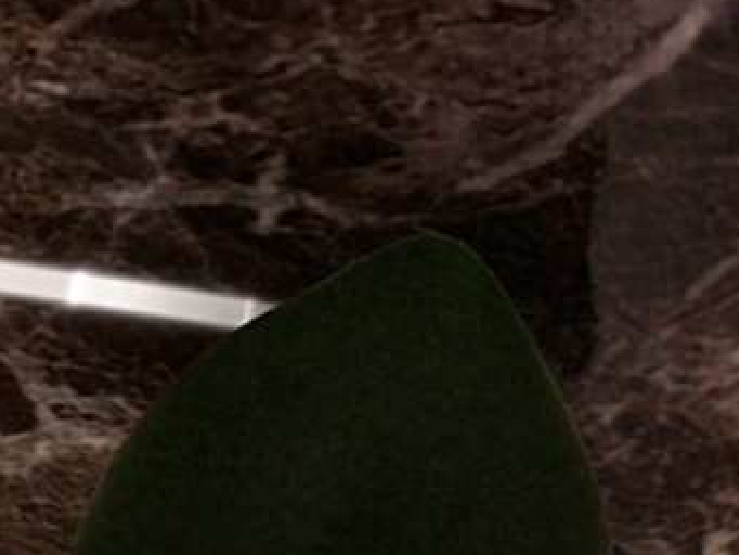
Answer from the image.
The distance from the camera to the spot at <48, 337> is 11.4 cm.
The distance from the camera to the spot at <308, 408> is 6.9 cm.
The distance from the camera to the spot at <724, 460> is 12.4 cm.
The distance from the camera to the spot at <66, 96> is 9.5 cm.
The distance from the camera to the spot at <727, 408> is 11.9 cm.
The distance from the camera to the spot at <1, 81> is 9.4 cm.
